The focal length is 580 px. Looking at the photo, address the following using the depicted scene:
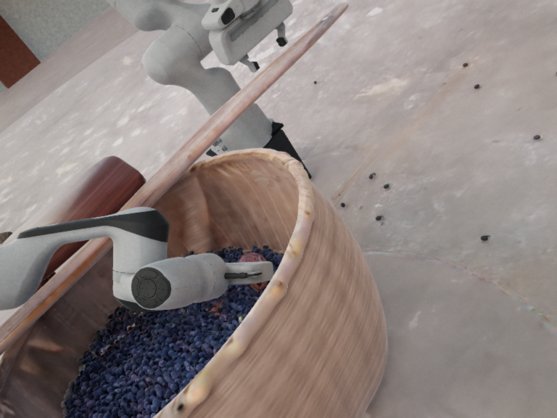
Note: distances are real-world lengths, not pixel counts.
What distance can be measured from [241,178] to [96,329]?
0.456 metres

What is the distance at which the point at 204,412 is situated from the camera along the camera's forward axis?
68.9cm

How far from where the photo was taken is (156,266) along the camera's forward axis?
955mm

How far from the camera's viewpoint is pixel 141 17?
1436mm

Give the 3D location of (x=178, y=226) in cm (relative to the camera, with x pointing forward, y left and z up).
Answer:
(132.3, 23.0, -4.1)

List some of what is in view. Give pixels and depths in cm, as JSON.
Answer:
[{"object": "long wooden pole", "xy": [192, 149], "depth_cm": 120.0}]

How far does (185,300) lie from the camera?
3.225 ft

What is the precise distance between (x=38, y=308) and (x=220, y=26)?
635 mm

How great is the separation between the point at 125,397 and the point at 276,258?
0.407 meters

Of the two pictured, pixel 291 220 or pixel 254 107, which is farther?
pixel 254 107

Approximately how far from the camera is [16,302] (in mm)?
989

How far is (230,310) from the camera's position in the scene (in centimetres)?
117.4

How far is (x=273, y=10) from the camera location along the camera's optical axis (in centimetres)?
119.9

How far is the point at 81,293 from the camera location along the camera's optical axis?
4.094ft

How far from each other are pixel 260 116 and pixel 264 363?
997 millimetres

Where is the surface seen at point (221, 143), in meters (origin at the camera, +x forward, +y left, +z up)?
(1.651, 0.162, 0.187)

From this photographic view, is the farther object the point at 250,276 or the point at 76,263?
the point at 76,263

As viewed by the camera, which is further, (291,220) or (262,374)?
(291,220)
